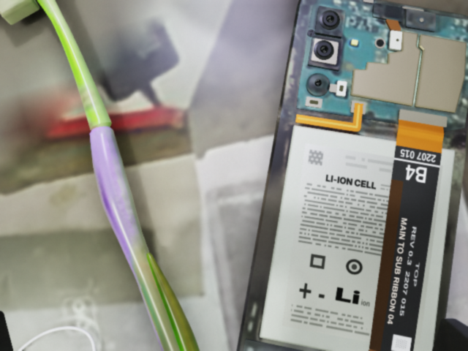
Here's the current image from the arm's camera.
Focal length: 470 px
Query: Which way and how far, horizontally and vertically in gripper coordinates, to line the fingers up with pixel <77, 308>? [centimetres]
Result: 5.7 to the left, 4.1 down
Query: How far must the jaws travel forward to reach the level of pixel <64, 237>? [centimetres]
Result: 6.9
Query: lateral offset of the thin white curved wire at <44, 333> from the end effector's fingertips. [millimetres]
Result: 68 to the left
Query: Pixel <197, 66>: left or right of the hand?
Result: left
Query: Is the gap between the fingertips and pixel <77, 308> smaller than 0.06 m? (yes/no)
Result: no
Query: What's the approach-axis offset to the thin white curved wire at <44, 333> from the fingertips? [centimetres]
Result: 4.8
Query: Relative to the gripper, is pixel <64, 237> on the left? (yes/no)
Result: yes
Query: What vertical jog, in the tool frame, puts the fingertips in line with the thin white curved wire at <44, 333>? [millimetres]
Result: 47 down
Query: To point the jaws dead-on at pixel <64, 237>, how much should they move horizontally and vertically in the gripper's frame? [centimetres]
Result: 6.2 to the left, 1.9 down
